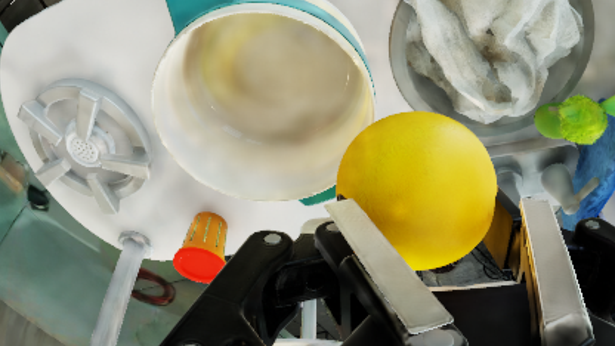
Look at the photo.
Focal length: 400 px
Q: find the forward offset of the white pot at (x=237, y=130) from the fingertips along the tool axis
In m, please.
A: 0.114 meters
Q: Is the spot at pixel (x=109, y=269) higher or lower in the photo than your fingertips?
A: Lower
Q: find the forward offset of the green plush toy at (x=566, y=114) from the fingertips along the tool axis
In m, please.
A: 0.097 meters
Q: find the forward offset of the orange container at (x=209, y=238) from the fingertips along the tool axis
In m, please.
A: 0.150 meters
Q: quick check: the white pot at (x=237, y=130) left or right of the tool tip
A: Left
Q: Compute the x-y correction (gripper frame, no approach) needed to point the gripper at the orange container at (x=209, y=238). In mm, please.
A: Left 153 millimeters and down 110 millimeters
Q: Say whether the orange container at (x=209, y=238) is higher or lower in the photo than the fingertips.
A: Lower
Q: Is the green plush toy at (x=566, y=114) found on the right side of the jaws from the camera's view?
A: Yes
